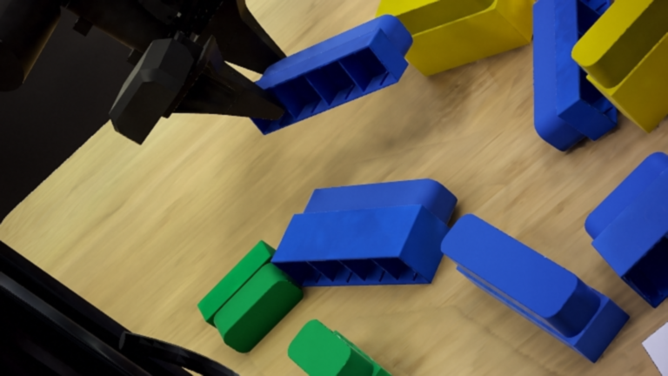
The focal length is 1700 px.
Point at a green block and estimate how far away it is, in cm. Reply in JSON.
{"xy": [242, 290], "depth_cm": 112.3}
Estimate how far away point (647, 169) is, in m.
0.906
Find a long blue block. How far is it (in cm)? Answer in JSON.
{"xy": [376, 57], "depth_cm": 110.1}
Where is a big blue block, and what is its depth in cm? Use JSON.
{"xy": [387, 227], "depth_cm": 104.2}
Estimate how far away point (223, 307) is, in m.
1.126
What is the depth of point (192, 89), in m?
1.115
